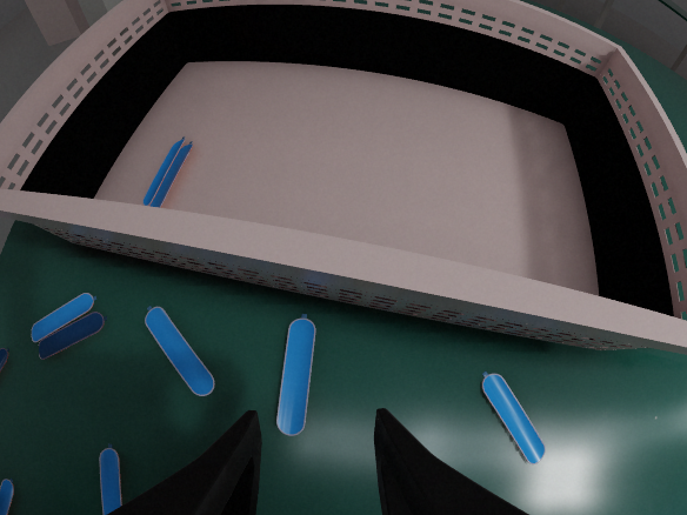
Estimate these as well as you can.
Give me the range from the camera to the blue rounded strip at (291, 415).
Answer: 158 mm
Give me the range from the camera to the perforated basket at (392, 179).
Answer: 221 mm
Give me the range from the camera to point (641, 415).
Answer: 157 mm
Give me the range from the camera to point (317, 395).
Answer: 164 mm
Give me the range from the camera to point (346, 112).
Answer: 249 mm
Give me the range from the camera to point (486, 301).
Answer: 88 mm
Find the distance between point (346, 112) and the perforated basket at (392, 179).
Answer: 72 mm
